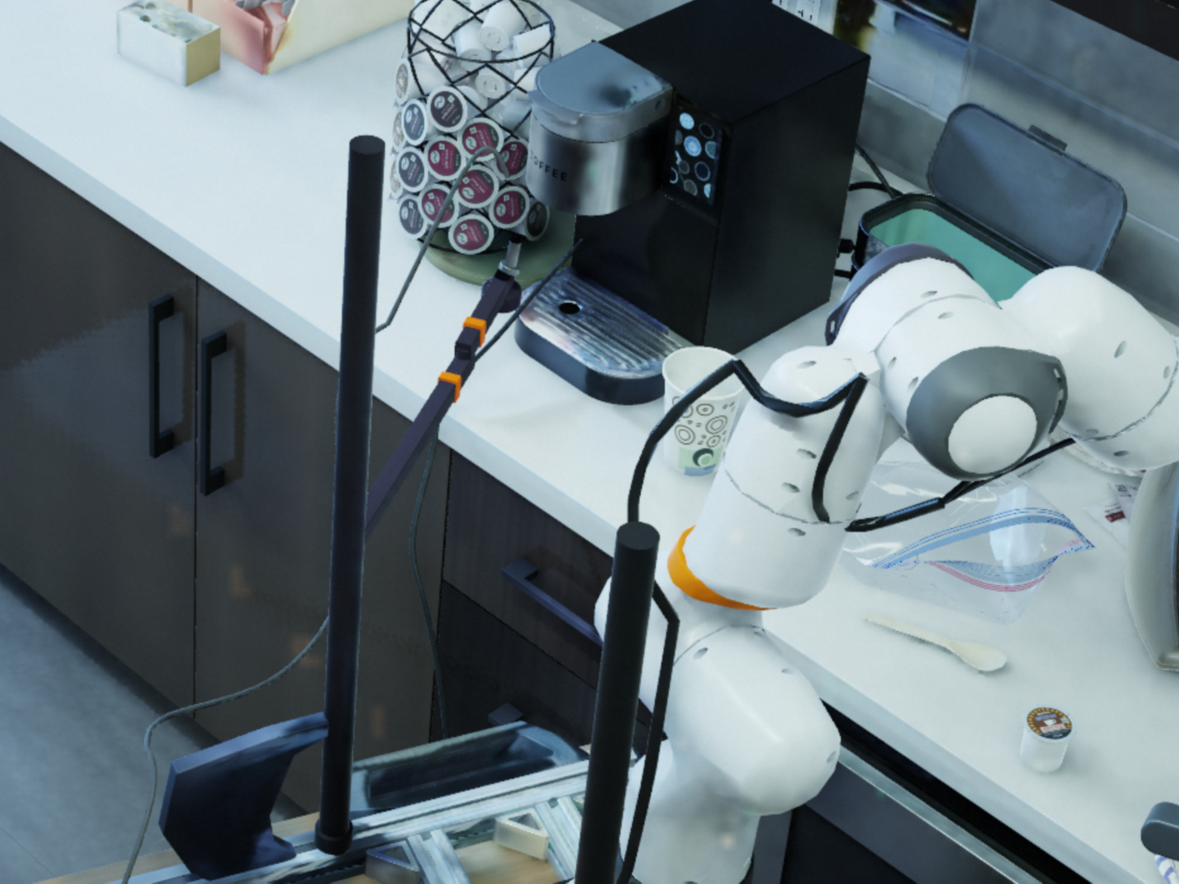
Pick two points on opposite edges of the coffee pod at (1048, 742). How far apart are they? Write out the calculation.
Actual size ≈ 6.2 cm
Opposite edges: (1047, 772), (1050, 704)
Apparent size = sqrt((1050 - 1047)^2 + (772 - 704)^2) = 68 px
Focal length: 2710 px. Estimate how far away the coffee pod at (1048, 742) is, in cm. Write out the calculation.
Depth = focal length * actual size / apparent size = 2710 * 6.2 / 68 = 247.1 cm
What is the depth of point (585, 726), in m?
2.90
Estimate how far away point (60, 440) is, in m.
3.47
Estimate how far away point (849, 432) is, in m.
1.99
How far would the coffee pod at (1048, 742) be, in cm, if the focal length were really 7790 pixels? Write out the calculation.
Depth = focal length * actual size / apparent size = 7790 * 6.2 / 68 = 710.3 cm
